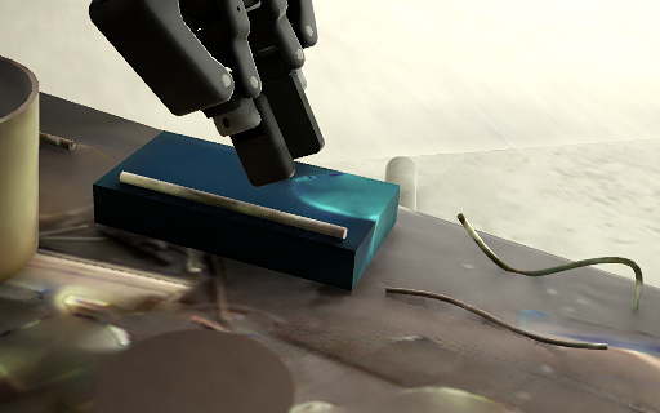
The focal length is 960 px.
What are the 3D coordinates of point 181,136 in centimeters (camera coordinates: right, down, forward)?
(-8.2, -3.9, 53.0)

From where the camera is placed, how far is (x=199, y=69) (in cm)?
37.2

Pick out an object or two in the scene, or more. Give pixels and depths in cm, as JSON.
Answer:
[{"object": "thin rod", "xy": [303, 222], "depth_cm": 44.9}]

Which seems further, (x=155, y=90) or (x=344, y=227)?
(x=344, y=227)

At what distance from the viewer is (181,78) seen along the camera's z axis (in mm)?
377

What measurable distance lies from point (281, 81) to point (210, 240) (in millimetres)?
86

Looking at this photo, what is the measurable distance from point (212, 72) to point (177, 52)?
17 mm

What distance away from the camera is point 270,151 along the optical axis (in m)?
0.413

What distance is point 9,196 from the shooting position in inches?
16.41

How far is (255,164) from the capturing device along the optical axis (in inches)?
16.49

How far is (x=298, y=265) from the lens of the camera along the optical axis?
453 millimetres

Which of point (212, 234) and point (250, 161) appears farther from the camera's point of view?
point (212, 234)

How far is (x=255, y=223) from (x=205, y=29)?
10.0 cm

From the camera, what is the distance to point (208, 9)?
39.4cm

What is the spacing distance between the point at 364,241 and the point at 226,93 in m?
0.107

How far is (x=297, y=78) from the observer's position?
43.7cm

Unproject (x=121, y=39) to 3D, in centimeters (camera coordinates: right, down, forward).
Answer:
(-7.9, -6.4, 36.8)

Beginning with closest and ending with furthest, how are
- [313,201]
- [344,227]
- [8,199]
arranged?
[8,199]
[344,227]
[313,201]
